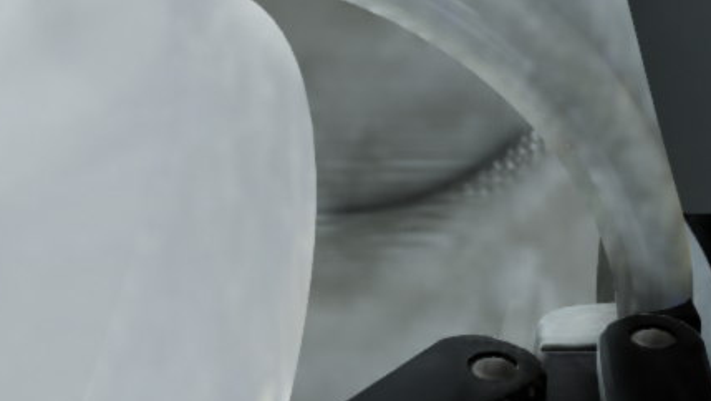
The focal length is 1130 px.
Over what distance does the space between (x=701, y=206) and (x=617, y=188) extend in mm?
265

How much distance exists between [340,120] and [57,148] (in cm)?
20.6

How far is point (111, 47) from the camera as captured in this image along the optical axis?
0.08 m

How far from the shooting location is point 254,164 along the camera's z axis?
0.07m

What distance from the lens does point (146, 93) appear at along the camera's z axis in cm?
7.0

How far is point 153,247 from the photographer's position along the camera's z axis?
6.2 cm

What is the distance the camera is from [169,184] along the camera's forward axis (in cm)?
6.4

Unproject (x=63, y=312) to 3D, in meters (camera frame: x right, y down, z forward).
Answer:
(-0.016, 0.006, 0.062)

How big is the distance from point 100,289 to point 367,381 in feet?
0.56

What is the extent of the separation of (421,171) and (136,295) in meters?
0.23

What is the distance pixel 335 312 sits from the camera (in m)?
0.25

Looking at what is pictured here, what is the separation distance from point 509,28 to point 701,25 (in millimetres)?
241

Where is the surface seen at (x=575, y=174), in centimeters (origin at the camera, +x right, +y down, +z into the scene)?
(2.5, -0.3, 12.7)

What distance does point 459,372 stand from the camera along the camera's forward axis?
4.64 inches

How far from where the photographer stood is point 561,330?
13.6 cm

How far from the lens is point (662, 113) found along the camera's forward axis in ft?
1.17

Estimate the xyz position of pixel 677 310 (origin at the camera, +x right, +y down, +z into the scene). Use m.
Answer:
(0.038, 0.013, 0.133)
